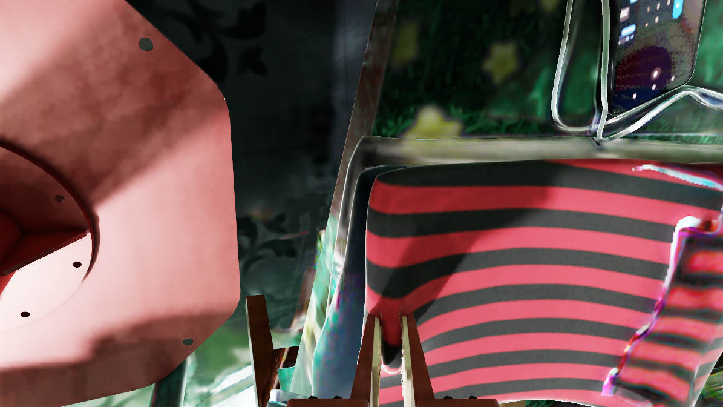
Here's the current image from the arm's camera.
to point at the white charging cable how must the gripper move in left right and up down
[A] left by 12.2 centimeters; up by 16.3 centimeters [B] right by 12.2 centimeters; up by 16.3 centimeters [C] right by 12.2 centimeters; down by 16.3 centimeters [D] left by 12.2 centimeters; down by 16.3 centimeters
[B]

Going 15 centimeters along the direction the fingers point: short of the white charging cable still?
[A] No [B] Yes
[A]

